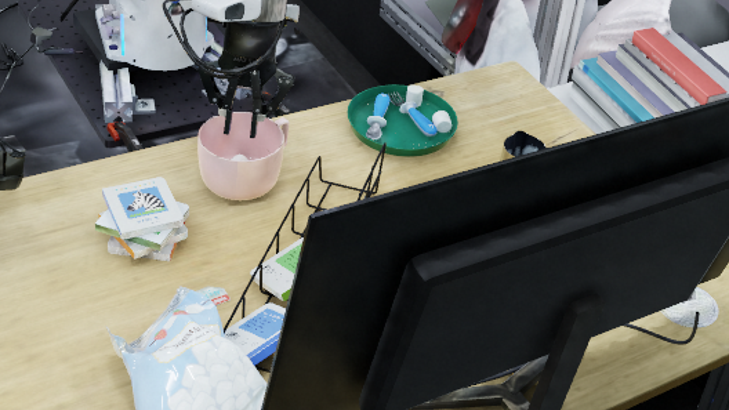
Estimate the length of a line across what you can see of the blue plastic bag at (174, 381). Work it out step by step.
Physical span ≈ 13.5 cm
Edges: (135, 403), (238, 346)
Span in the image = √((238 - 135)² + (403 - 346)²) = 118 px
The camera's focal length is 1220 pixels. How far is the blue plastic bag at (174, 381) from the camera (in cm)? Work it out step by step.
Depth = focal length × physical span / span in the image = 1220 × 13.5 / 118 = 139.6 cm
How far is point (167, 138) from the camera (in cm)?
201.4
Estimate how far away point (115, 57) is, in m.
2.033
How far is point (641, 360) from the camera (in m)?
1.707
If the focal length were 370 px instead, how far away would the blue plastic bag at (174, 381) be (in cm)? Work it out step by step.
Depth = focal length × physical span / span in the image = 370 × 13.5 / 118 = 42.3 cm
